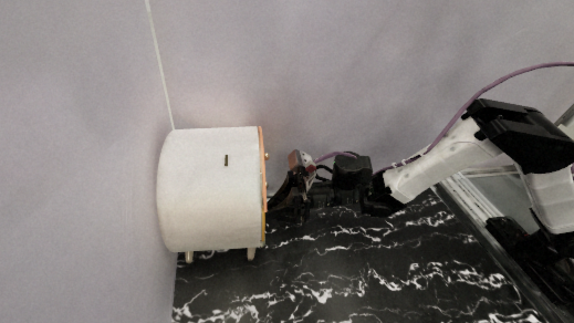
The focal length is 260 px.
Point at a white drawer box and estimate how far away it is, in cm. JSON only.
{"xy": [218, 208], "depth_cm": 42.1}
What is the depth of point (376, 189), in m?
0.520
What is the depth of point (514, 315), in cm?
49.9
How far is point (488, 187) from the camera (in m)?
0.757
